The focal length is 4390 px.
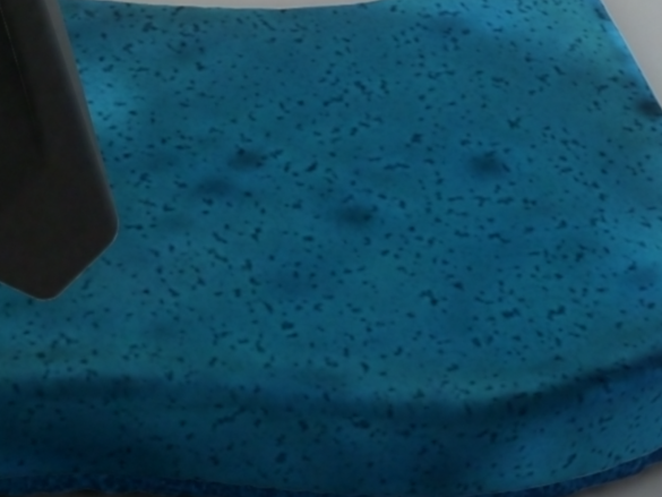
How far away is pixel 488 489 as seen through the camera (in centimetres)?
44.4

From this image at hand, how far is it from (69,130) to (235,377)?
0.04m

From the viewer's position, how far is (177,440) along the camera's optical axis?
0.44m

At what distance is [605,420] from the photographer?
0.44m

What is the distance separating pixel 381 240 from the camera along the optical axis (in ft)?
1.49

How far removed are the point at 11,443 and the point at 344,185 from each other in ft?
0.15

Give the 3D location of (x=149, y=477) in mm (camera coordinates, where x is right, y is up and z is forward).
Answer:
(-18, -23, 445)

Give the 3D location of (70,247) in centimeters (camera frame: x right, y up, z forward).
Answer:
(-2.5, 0.0, 42.1)

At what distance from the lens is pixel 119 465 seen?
1.456ft

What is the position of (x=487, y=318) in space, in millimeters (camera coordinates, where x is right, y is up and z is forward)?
(16, -7, 445)

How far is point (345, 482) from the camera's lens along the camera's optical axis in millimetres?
442

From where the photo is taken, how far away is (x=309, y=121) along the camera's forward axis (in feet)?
1.53

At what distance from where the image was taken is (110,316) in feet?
1.46

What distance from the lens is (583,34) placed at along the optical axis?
0.48m

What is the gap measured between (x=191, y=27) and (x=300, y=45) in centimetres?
1.2
